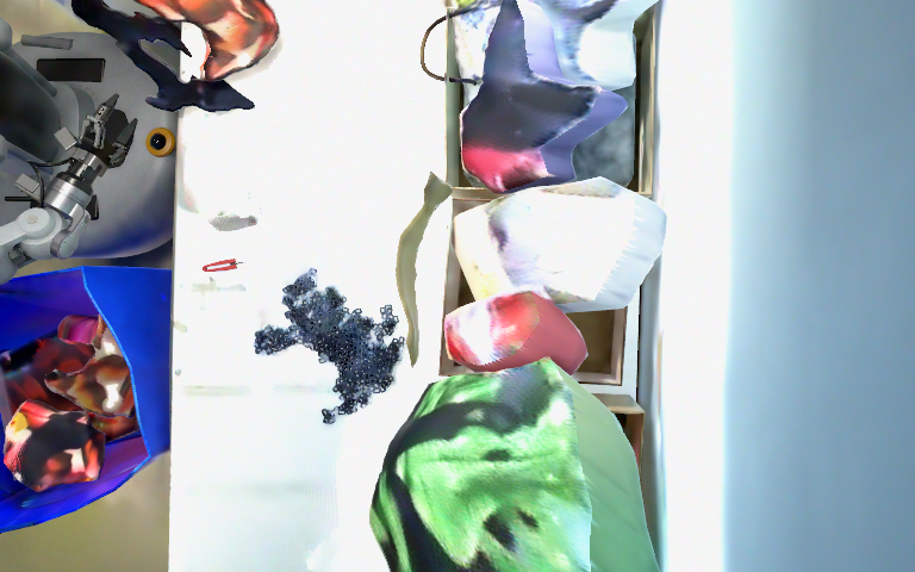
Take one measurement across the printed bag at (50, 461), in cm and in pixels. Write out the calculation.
Actual size ≈ 18.5 cm
Opposite edges: (45, 489), (62, 411)
Size in the image = √((62 − 45)² + (489 − 411)²) = 80 px
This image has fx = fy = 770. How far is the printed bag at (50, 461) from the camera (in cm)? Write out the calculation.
Distance = focal length × actual size / size in the image = 770 × 18.5 / 80 = 178.1 cm
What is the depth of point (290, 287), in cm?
150.3
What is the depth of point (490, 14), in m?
1.271
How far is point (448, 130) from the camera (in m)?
1.313
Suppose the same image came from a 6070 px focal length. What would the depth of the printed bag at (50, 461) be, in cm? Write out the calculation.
Distance = focal length × actual size / size in the image = 6070 × 18.5 / 80 = 1403.7 cm
